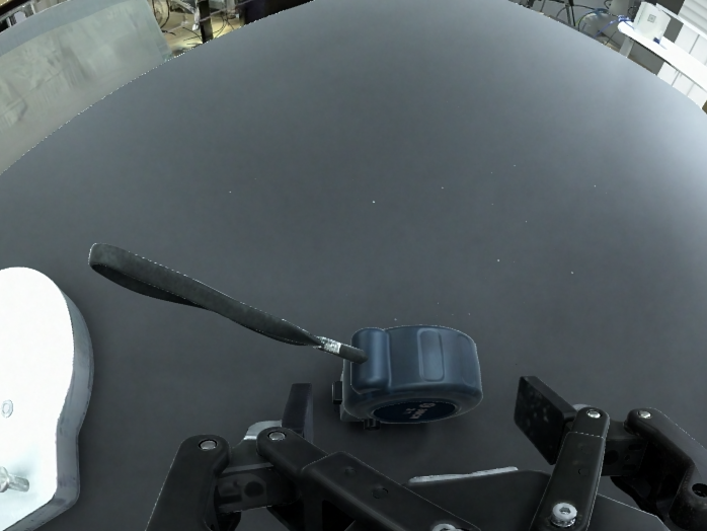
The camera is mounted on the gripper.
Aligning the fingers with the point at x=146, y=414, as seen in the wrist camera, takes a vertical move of 25 millimeters down.
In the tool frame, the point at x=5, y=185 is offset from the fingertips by 351 millimeters left, 122 millimeters up and 141 millimeters forward.
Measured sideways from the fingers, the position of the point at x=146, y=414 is 133 millimeters left.
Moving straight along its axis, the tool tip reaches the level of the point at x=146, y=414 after 19 millimeters.
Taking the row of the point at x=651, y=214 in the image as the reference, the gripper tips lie below it.
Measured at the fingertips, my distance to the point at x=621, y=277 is 207 millimeters.
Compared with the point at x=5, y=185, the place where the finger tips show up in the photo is lower.
